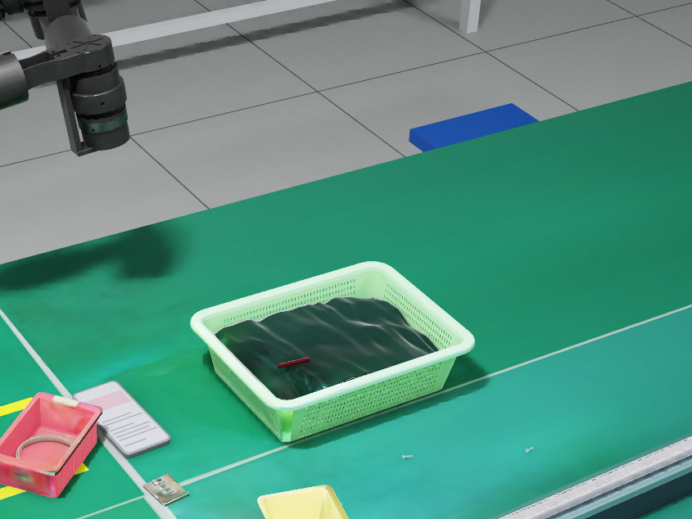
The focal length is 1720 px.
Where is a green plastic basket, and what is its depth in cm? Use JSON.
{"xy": [264, 405], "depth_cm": 232.6}
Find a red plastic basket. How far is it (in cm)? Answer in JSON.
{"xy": [55, 462], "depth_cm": 226.7}
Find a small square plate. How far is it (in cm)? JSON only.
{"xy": [161, 486], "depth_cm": 223.5}
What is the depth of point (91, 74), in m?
2.333
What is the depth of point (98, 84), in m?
2.325
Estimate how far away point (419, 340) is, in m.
2.445
